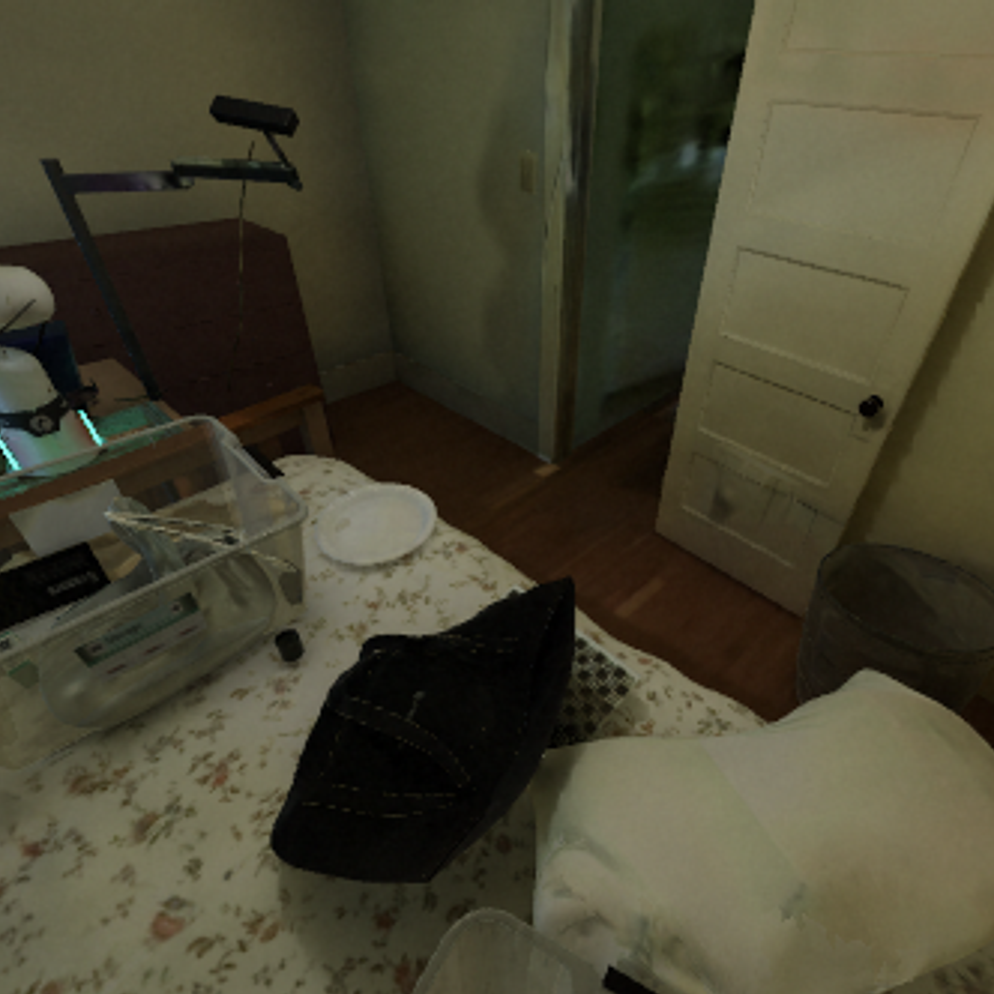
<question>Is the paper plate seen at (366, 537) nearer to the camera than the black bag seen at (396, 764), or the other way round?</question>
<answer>Should be the black bag.</answer>
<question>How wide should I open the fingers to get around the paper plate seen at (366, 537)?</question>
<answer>25.2 cm</answer>
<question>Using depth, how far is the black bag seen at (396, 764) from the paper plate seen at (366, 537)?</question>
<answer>approx 60.1 cm</answer>
